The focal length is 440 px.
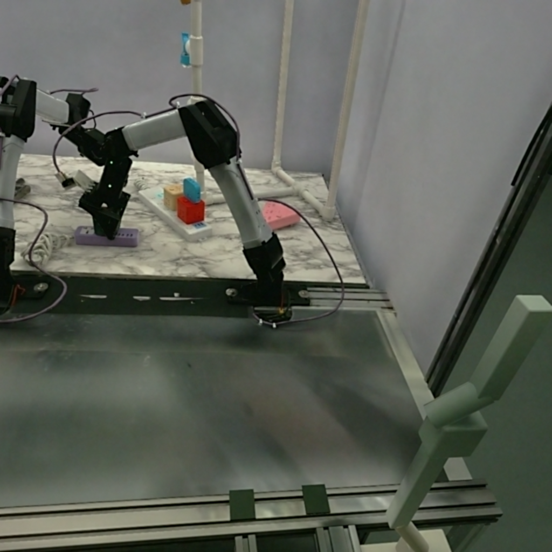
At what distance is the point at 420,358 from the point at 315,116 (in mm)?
1025

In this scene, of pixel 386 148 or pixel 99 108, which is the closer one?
pixel 386 148

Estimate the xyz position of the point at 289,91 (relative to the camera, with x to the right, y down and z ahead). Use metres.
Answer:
(0.049, -0.651, 1.568)

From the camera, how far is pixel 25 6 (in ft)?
4.437

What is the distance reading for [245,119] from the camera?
1.611 metres

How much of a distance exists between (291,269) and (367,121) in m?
0.522

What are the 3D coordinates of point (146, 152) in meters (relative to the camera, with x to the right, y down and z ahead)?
(-0.479, -0.459, 1.644)

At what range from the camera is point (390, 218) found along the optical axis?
1153 millimetres

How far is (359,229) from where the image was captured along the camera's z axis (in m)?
1.390

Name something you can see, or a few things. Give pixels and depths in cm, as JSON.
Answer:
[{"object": "white power strip", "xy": [194, 234], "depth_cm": 122.9}, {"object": "blue plug", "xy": [194, 186], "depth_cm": 120.4}, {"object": "purple power strip", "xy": [124, 238], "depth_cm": 116.8}, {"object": "red cube plug", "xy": [185, 209], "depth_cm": 123.3}]

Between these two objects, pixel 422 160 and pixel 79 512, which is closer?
pixel 79 512

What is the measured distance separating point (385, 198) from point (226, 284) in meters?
0.480

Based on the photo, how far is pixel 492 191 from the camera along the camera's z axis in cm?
74.3

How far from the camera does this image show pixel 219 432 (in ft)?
2.504

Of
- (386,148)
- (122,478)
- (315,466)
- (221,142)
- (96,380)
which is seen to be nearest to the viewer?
(122,478)

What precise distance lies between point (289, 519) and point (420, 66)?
0.955 metres

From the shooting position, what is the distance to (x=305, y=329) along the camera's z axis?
3.283 feet

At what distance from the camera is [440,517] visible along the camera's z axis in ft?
2.263
